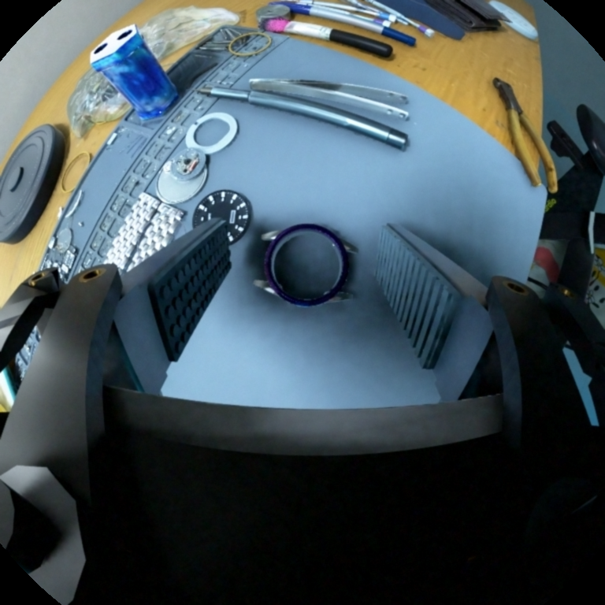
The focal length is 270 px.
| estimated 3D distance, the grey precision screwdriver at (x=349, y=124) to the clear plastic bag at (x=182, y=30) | 0.180 m |
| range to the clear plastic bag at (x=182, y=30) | 0.121 m |
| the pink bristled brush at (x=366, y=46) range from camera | 0.124 m |
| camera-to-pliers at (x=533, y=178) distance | 0.124 m |
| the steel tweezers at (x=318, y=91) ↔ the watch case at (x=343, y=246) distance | 0.101 m |
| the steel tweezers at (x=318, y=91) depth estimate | 0.125 m |
